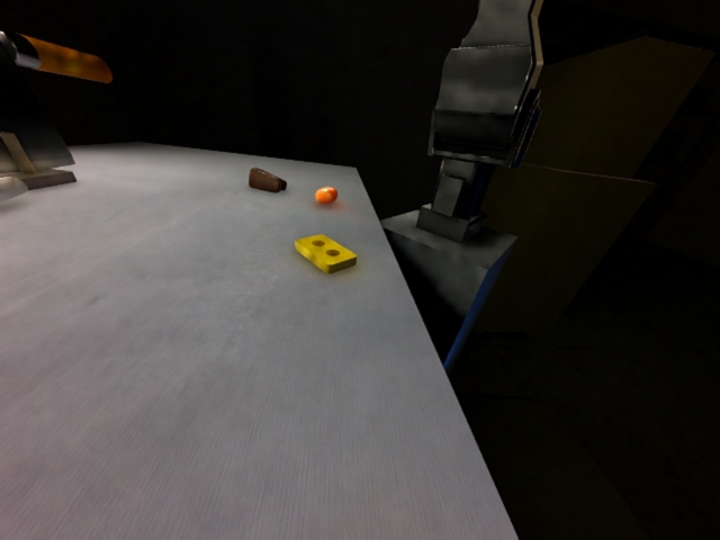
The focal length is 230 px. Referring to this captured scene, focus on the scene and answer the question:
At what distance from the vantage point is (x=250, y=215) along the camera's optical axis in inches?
10.00

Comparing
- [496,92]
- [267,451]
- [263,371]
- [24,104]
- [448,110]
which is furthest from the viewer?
[24,104]

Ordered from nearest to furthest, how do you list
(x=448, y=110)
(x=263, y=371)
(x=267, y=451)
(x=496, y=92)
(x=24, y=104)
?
(x=267, y=451)
(x=263, y=371)
(x=496, y=92)
(x=448, y=110)
(x=24, y=104)

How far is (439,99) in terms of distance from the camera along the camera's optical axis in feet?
0.68

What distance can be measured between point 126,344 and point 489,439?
731 millimetres

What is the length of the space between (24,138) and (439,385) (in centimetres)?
46.9

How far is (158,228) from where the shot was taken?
0.20 metres

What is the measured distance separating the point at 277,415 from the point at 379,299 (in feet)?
0.28

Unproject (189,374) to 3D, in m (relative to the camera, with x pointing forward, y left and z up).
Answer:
(0.094, 0.070, -0.042)

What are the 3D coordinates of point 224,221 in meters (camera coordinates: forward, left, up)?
(0.232, 0.136, 0.049)

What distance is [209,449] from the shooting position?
7.4cm

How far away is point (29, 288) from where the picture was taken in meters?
0.12

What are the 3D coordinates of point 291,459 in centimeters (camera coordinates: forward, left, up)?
(7.4, 2.2, -6.1)

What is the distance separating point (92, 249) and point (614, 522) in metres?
0.92

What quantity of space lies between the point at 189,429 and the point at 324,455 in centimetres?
4.6

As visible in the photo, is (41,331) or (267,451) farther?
(41,331)

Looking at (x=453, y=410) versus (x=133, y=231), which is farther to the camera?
(x=133, y=231)

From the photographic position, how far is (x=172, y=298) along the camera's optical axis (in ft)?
0.43

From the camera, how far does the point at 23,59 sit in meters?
0.25

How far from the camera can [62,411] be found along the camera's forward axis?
0.08 m

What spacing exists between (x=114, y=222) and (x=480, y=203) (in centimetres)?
35.6

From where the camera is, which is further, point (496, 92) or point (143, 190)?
point (143, 190)

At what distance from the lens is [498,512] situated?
0.07 metres
